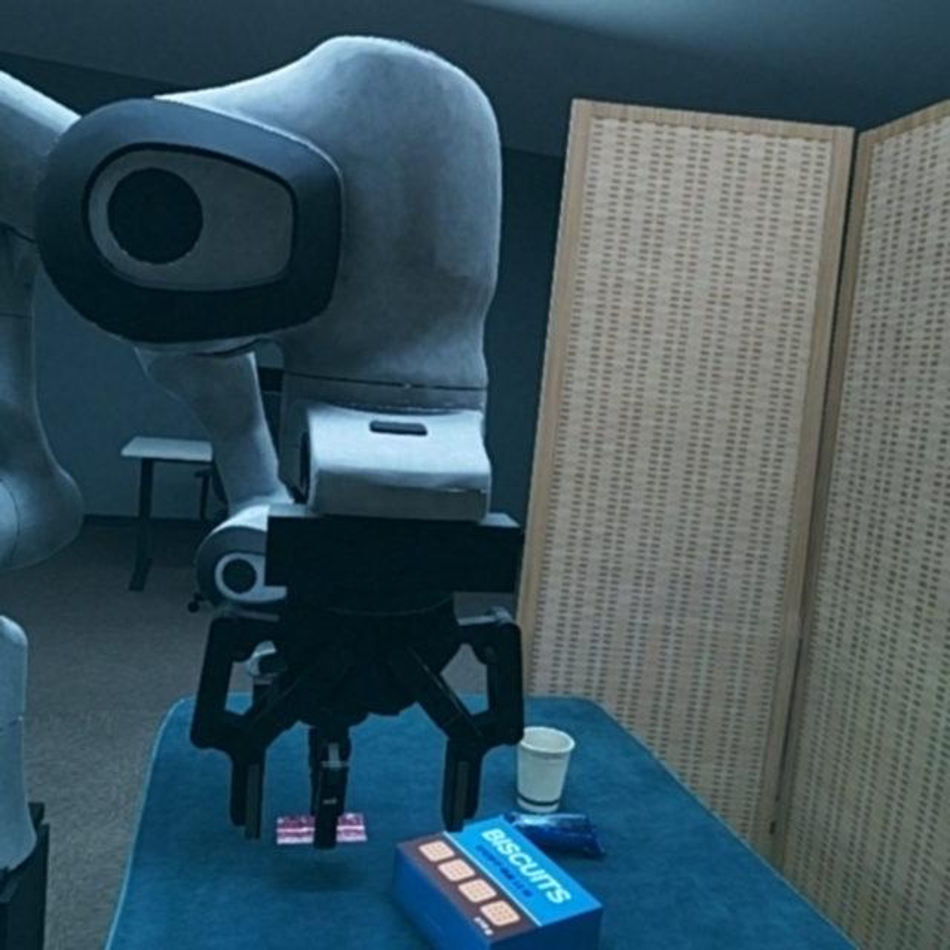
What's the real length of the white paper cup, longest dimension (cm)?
roughly 10.4 centimeters
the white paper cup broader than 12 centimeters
no
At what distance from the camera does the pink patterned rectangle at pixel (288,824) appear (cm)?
roughly 87.4 centimeters
